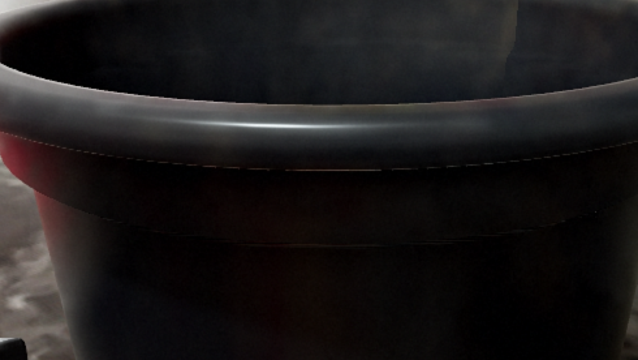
Q1. Tell me the distance from the camera to point (120, 12). Reply in plain English.
A1. Looks like 12.5 cm.

Q2. Would you say point (281, 227) or point (595, 63) is farther from the camera? Reply in plain English.
A2. Probably point (595, 63).

Q3. Is point (9, 42) farther from the camera than point (283, 135)?
A3. yes

Q4. What's the straight distance from point (283, 135) over to point (9, 42)? Reply in plain English.
A4. It comes to 5.6 cm.

Q5. What's the camera's distance to point (336, 252)? Reply in plain English.
A5. Approximately 6.9 cm.

